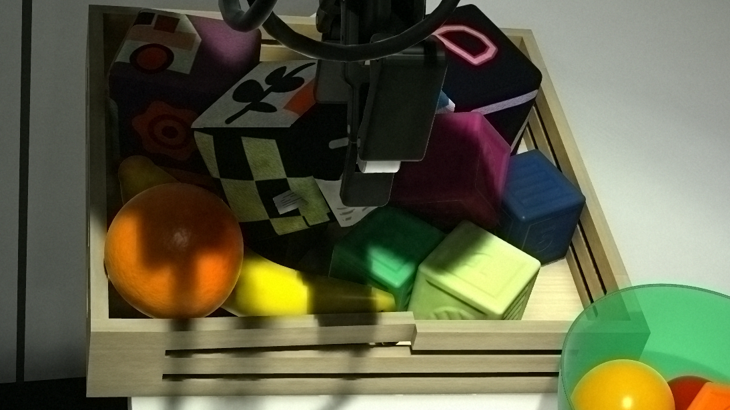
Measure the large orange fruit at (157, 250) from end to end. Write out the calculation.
True span ~ 7.0 cm
Edge pixels: (104, 250), (243, 250)
Apparent span = 243 - 104 = 139 px
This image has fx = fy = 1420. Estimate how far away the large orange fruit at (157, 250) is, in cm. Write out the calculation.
Distance from the camera = focal length * true span / apparent span = 1420 * 7.0 / 139 = 71.5 cm
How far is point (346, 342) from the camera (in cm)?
75.0
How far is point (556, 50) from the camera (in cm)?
106.5
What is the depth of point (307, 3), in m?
1.403
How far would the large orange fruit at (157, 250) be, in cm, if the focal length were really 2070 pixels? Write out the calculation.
Distance from the camera = focal length * true span / apparent span = 2070 * 7.0 / 139 = 104.2 cm
